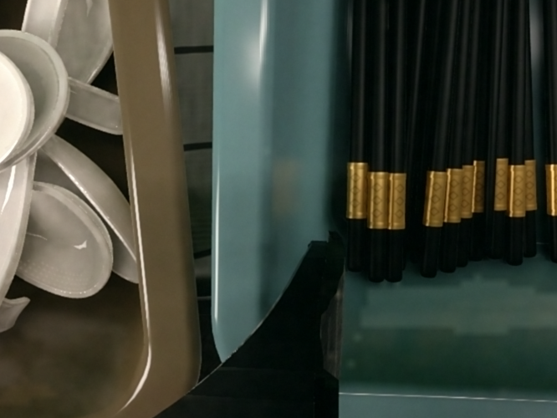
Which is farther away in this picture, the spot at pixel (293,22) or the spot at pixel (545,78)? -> The spot at pixel (545,78).
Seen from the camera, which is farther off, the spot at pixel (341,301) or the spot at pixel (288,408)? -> The spot at pixel (341,301).
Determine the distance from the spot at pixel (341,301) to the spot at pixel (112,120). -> Approximately 11.7cm.
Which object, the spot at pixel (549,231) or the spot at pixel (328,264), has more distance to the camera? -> The spot at pixel (549,231).
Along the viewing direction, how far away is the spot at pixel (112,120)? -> Approximately 18.3cm.
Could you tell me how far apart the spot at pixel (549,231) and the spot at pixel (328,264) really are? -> Approximately 14.0cm.
